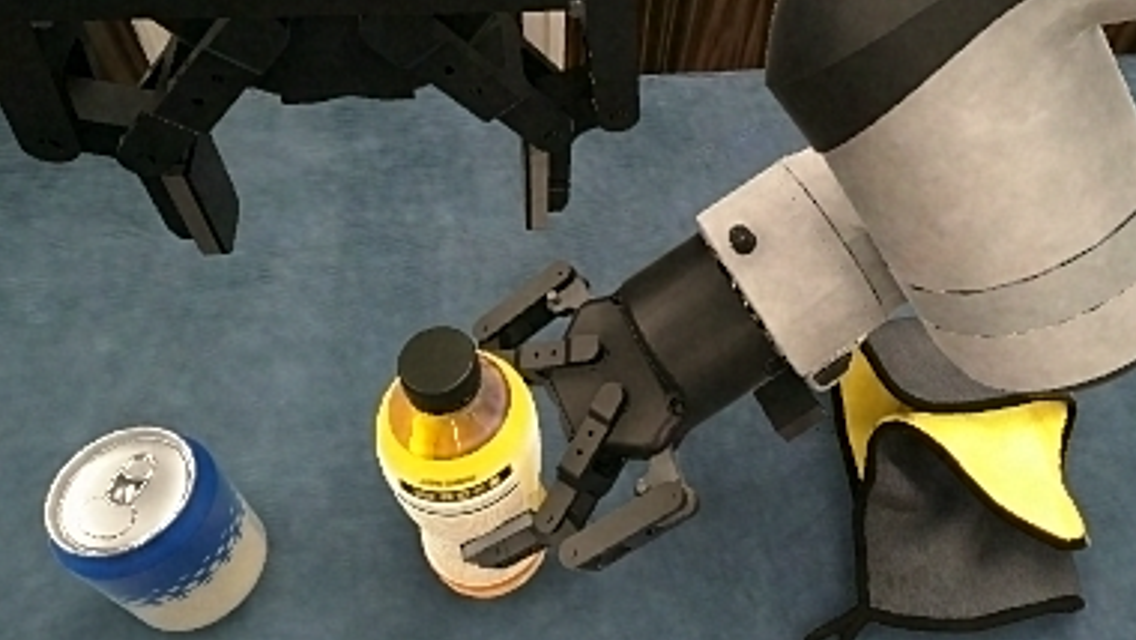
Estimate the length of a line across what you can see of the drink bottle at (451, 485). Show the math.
True span ≈ 6.0 cm
Opposite edges: (400, 504), (540, 454)
Span in pixels = √((540 − 400)² + (504 − 454)²) = 149 px
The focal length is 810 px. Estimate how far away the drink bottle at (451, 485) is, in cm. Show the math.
Depth = focal length × true span / span in pixels = 810 × 6.0 / 149 = 32.6 cm
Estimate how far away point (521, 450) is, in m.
0.331
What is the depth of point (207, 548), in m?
0.370
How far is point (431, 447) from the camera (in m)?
0.310
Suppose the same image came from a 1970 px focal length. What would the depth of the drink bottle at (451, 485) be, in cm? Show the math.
Depth = focal length × true span / span in pixels = 1970 × 6.0 / 149 = 79.3 cm
